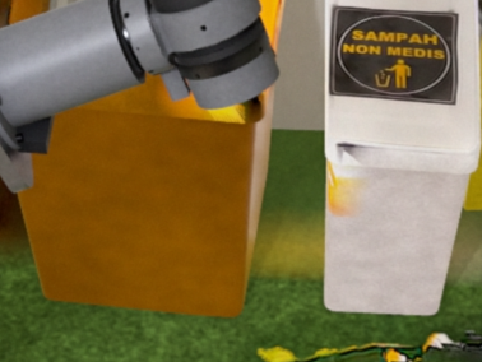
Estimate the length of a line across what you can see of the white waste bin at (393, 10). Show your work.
True size ≈ 18.9 cm
Opposite edges: (325, 137), (480, 138)
Apparent size = √((480 - 325)² + (138 - 137)²) = 155 px
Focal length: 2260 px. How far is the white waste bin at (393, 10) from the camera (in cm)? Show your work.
Depth = focal length · true size / apparent size = 2260 · 18.9 / 155 = 275.6 cm
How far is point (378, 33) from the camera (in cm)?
287.2
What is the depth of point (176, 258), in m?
2.983
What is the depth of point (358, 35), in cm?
287.1
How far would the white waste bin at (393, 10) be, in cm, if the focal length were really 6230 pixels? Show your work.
Depth = focal length · true size / apparent size = 6230 · 18.9 / 155 = 759.7 cm
